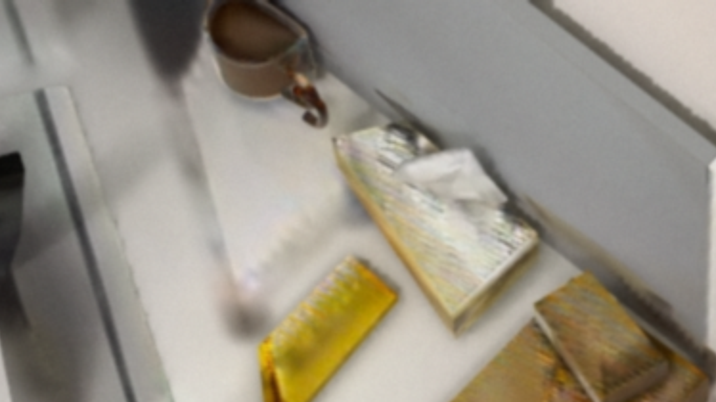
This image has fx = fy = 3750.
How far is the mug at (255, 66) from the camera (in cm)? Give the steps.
Actual size: about 10.9 cm
Edge pixels: (220, 77), (311, 51)
Size in pixels = sqrt((311 - 220)^2 + (77 - 51)^2) = 95 px
Distance from the camera = focal length * actual size / size in pixels = 3750 * 10.9 / 95 = 430.3 cm
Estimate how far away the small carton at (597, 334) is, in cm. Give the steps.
Actual size: about 14.0 cm
Edge pixels: (563, 286), (639, 393)
Size in pixels = sqrt((639 - 563)^2 + (393 - 286)^2) = 131 px
Distance from the camera = focal length * actual size / size in pixels = 3750 * 14.0 / 131 = 400.8 cm
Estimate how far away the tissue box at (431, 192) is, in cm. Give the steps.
Actual size: about 22.7 cm
Edge pixels: (384, 124), (501, 294)
Size in pixels = sqrt((501 - 384)^2 + (294 - 124)^2) = 206 px
Distance from the camera = focal length * actual size / size in pixels = 3750 * 22.7 / 206 = 413.2 cm
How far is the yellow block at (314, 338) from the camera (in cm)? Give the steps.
Actual size: about 18.3 cm
Edge pixels: (264, 398), (371, 273)
Size in pixels = sqrt((371 - 264)^2 + (398 - 273)^2) = 165 px
Distance from the camera = focal length * actual size / size in pixels = 3750 * 18.3 / 165 = 415.9 cm
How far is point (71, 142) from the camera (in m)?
4.206
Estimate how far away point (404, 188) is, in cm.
409.4
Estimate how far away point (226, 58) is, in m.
4.121
